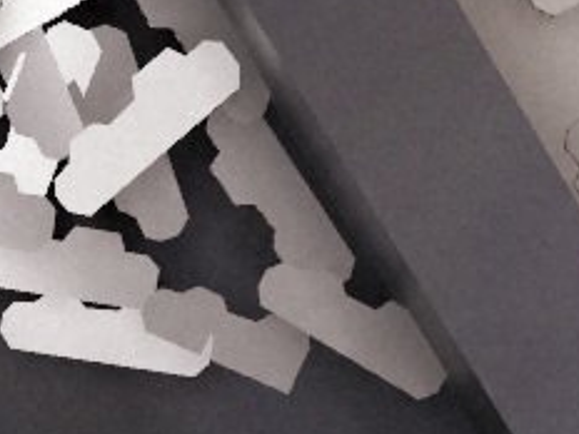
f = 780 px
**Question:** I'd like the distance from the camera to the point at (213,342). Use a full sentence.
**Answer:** The point at (213,342) sits 60 mm from the camera.

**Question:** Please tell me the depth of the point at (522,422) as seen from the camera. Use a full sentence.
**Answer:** The point at (522,422) appears at a camera distance of 57 mm.

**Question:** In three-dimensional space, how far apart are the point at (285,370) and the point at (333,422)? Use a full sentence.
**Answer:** In the real scene, the point at (285,370) and the point at (333,422) are separated by 6 mm, point to point.

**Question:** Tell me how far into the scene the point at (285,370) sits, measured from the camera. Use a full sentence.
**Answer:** The point at (285,370) sits 63 mm from the camera.

